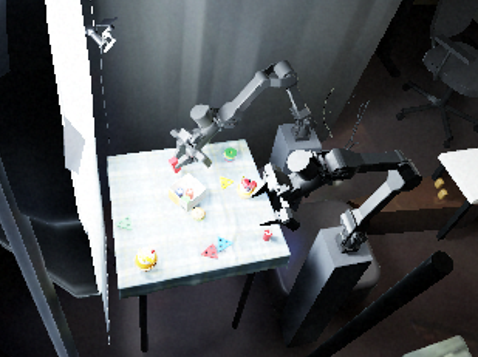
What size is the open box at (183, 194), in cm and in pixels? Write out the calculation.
True span ≈ 10.6 cm
Edges: (175, 203), (197, 181)
Span in the image = sqrt((197 - 175)^2 + (203 - 181)^2) = 31 px
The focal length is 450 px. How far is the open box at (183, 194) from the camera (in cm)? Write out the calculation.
Depth = focal length * true span / span in the image = 450 * 10.6 / 31 = 153.9 cm
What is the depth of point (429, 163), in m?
2.954
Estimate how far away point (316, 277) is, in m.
1.592
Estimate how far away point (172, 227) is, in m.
1.426
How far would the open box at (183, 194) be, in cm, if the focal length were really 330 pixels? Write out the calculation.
Depth = focal length * true span / span in the image = 330 * 10.6 / 31 = 112.8 cm
